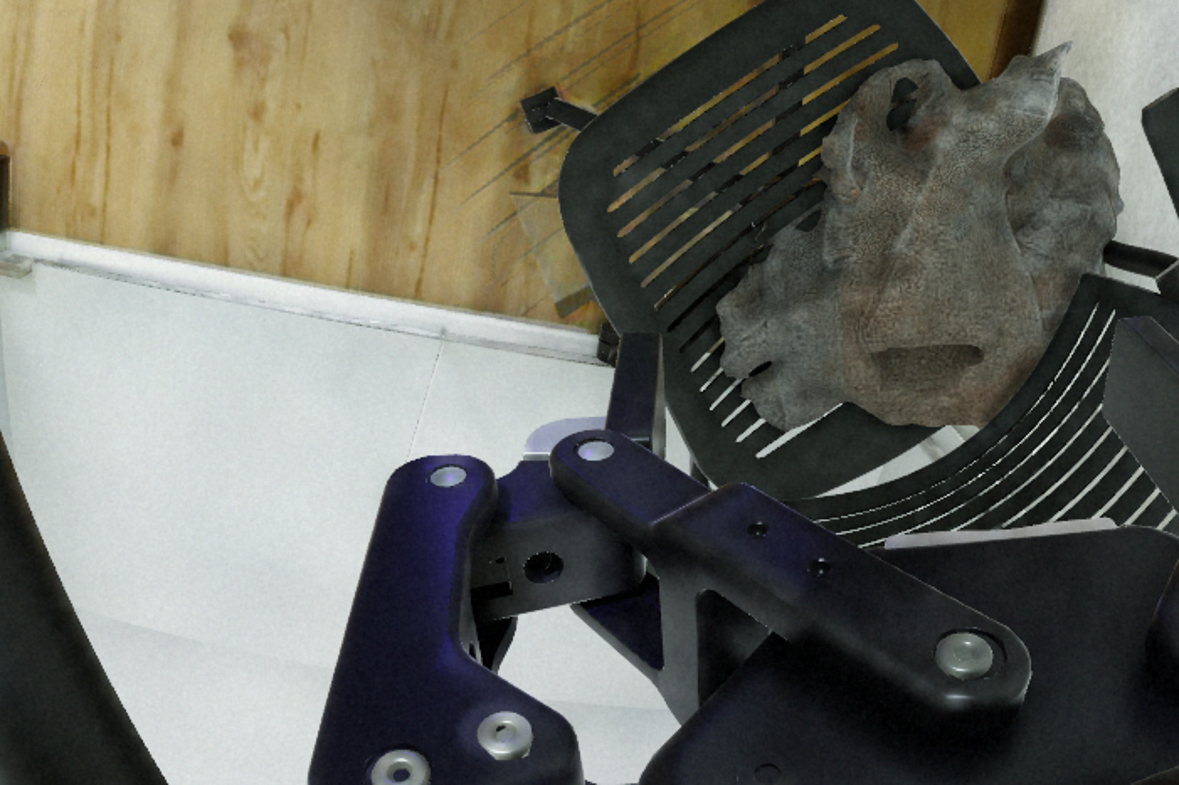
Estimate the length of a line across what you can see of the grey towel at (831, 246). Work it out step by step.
Physical size ≈ 37.9 cm
Edges: (758, 414), (915, 58)
Apparent size = √((915 − 758)² + (414 − 58)²) = 389 px
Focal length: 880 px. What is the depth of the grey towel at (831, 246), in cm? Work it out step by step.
Depth = focal length × physical size / apparent size = 880 × 37.9 / 389 = 85.7 cm
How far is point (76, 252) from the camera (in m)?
1.175
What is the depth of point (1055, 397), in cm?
77.9
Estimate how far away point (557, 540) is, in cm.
10.9
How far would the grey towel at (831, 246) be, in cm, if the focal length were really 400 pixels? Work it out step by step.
Depth = focal length × physical size / apparent size = 400 × 37.9 / 389 = 39.0 cm
